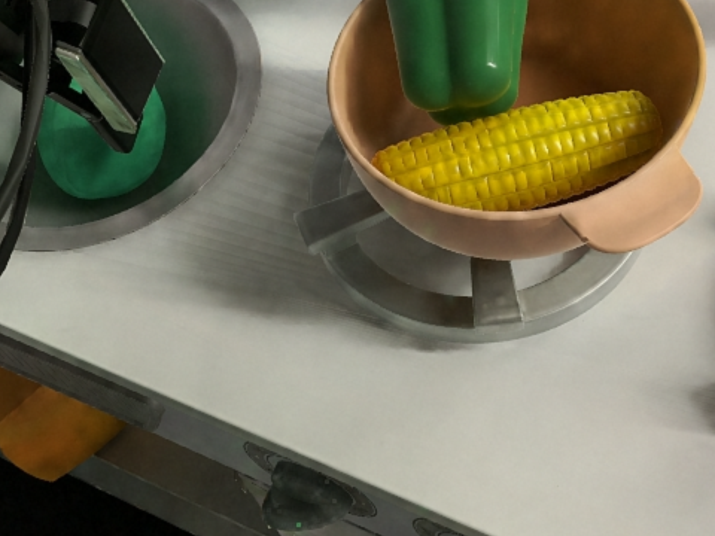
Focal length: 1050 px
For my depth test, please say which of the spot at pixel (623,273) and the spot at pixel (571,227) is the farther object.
the spot at pixel (623,273)
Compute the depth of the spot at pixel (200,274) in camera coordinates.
around 41.6 cm
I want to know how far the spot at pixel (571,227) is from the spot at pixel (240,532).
around 50.3 cm
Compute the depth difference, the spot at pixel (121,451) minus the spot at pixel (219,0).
around 18.4 cm
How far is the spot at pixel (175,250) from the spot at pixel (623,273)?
around 17.4 cm
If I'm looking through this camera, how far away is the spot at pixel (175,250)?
around 42.4 cm
